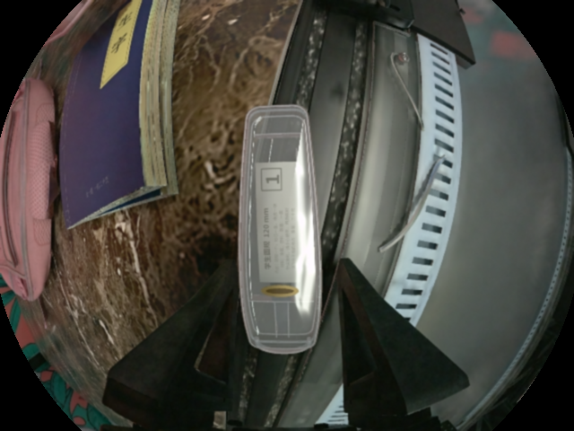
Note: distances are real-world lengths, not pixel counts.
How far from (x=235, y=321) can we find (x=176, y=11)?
230 mm

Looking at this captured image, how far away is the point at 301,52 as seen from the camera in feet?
0.323

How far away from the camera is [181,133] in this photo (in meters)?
0.107

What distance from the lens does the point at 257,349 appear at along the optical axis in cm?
12.5

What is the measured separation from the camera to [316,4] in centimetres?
9.2

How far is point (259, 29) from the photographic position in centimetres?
9.7

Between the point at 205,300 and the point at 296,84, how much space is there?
0.118 m

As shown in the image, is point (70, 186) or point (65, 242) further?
point (65, 242)

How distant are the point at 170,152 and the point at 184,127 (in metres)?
0.018

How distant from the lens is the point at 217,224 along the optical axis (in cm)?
11.2

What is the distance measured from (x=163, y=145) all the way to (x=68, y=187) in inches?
3.98

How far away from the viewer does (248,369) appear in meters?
0.128

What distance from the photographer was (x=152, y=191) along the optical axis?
9.2cm

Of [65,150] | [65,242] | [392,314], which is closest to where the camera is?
[392,314]

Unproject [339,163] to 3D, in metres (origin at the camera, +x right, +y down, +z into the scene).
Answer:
(0.029, -0.029, 0.109)

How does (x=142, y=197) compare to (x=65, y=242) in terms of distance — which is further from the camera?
(x=65, y=242)

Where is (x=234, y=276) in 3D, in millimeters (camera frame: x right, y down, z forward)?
(-26, 31, 98)
